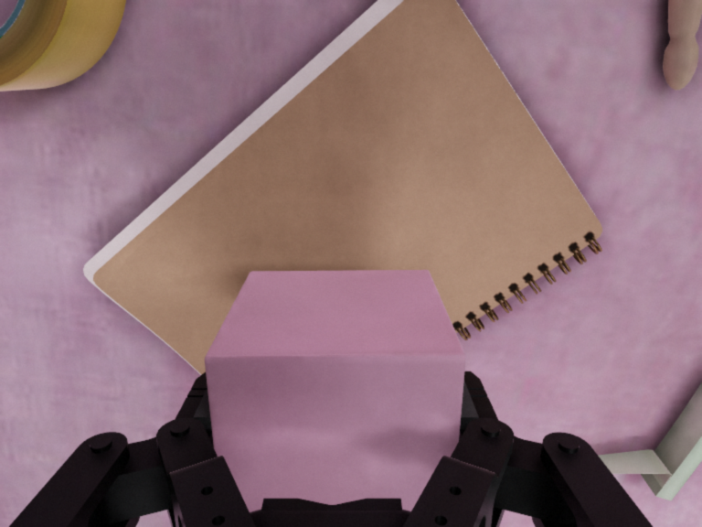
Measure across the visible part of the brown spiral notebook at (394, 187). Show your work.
Actual size ≈ 20.9 cm
Endpoints: (162, 341), (522, 104)
Apparent size = √((522 − 162)² + (341 − 104)²) = 431 px
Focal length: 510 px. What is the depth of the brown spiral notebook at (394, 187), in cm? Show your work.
Distance = focal length × actual size / apparent size = 510 × 20.9 / 431 = 24.7 cm
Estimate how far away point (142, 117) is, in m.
0.241
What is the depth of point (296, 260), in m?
0.251
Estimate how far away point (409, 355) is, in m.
0.135
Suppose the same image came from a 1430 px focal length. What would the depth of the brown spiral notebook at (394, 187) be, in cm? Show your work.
Distance = focal length × actual size / apparent size = 1430 × 20.9 / 431 = 69.3 cm
